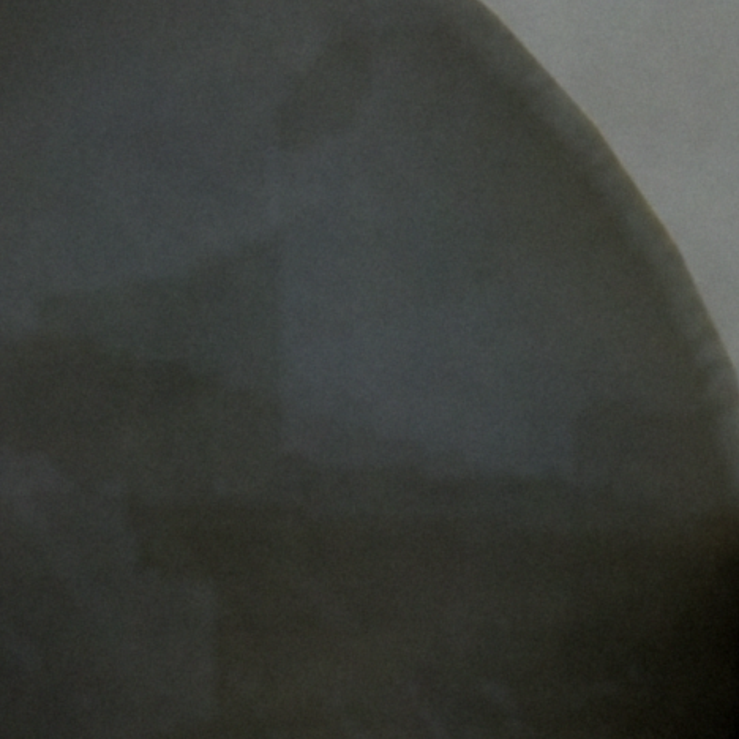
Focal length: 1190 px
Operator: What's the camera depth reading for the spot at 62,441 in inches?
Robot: Roughly 3.6 inches
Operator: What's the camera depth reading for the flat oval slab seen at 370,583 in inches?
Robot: Roughly 3.7 inches
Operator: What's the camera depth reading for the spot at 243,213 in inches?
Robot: Roughly 3.5 inches
